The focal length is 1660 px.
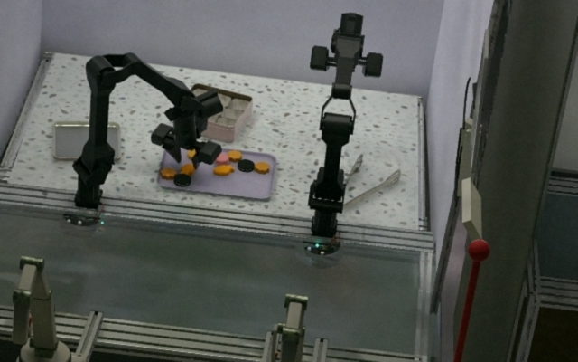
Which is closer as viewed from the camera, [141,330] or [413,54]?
[141,330]

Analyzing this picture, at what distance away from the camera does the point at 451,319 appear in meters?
5.531

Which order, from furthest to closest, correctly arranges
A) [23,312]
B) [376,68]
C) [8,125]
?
[8,125] > [376,68] > [23,312]

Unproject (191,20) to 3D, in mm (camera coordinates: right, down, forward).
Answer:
(-284, -465, 4827)

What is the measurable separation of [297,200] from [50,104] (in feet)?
2.588

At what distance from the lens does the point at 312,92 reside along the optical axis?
4.840m

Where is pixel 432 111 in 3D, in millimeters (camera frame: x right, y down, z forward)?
(410, -198, 4770)

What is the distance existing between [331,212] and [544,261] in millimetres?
561

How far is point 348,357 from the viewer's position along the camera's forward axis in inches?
152.22

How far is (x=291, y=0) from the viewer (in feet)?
15.642

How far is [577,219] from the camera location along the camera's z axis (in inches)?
174.56

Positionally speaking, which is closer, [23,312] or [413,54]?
[23,312]

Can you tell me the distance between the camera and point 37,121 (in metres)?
4.574

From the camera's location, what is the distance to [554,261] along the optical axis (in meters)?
4.263

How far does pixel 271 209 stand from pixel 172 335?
1.918 feet

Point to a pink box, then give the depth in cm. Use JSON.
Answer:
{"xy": [228, 132], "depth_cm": 455.2}

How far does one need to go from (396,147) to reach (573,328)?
992 millimetres

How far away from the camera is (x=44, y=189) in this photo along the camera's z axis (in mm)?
4309
